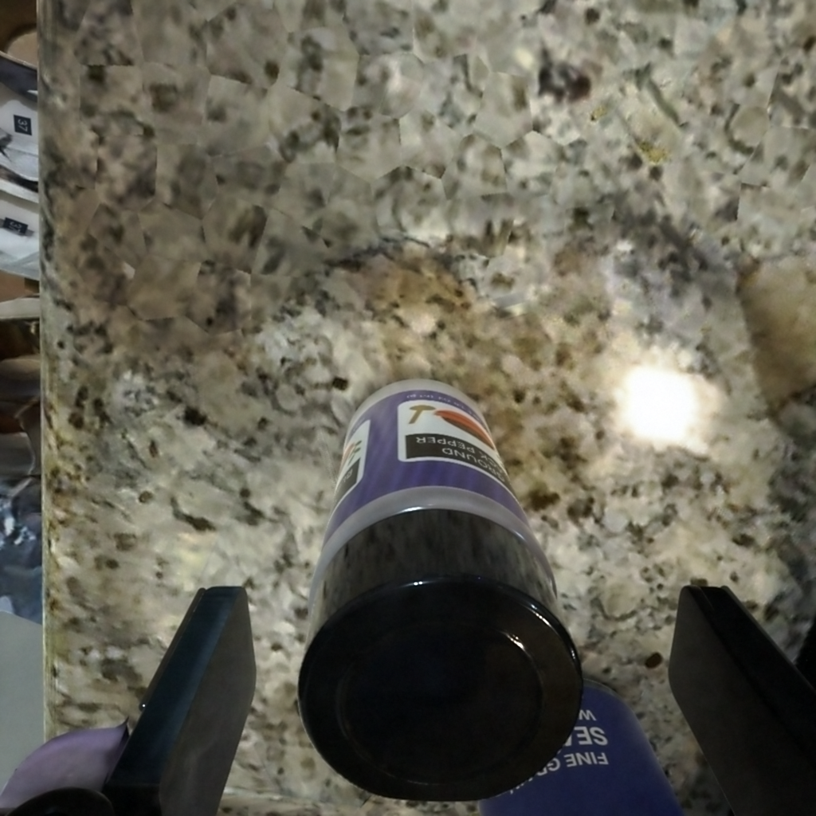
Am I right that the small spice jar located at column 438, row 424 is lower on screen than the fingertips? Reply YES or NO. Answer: NO.
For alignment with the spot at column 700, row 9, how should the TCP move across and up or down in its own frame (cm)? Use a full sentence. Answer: Move the gripper 7.0 centimeters to the right and 12.1 centimeters up.
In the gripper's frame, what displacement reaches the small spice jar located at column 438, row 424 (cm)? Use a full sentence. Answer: It's 0.1 centimeters to the left, 1.9 centimeters up and 4.5 centimeters forward.
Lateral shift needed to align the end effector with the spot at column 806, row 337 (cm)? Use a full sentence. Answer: Measured left/right from the fingertips, the spot at column 806, row 337 sits 11.7 centimeters to the right.
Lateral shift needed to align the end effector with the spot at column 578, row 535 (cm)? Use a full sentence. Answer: Measured left/right from the fingertips, the spot at column 578, row 535 sits 5.1 centimeters to the right.
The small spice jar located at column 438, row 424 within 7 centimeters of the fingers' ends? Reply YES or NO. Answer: YES
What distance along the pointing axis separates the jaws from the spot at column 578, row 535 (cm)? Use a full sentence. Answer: The approach-axis offset between the TCP and the spot at column 578, row 535 is 9.0 centimeters.
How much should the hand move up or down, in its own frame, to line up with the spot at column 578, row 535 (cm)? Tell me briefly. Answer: It's 3.9 centimeters down.
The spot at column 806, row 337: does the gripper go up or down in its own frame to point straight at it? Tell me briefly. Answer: Shift up.
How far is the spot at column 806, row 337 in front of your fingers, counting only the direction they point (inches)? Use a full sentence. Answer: To be level with the spot at column 806, row 337, the gripper must still advance 3.6 inches.
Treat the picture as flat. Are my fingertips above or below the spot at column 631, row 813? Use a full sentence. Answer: In the picture, the fingertips are above the spot at column 631, row 813.
